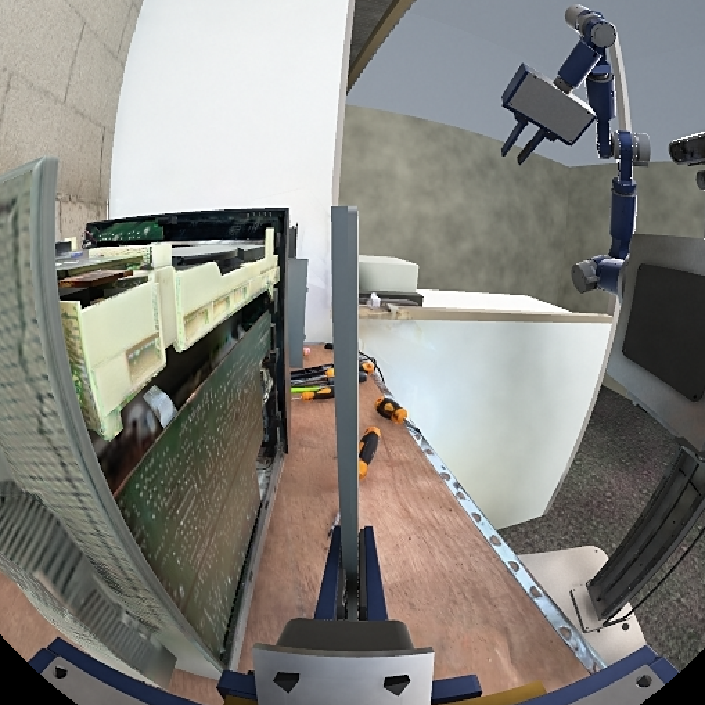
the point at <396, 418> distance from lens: 51.3 cm
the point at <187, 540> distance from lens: 14.2 cm
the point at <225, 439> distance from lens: 21.1 cm
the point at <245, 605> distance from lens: 20.5 cm
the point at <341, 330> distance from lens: 7.4 cm
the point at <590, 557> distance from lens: 77.0 cm
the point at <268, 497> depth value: 32.4 cm
